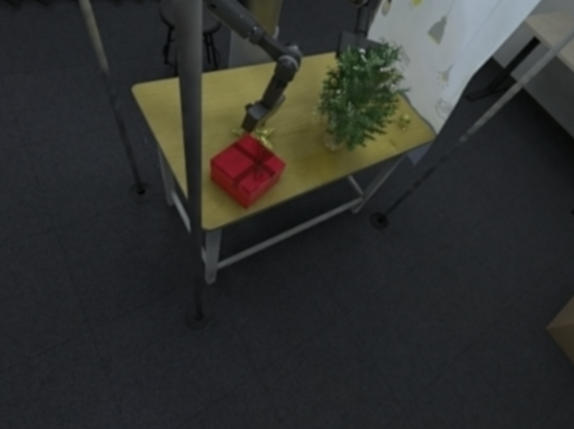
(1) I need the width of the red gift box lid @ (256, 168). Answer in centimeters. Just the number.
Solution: 15.8
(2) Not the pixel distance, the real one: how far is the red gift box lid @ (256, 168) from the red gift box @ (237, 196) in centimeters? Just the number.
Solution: 10.4
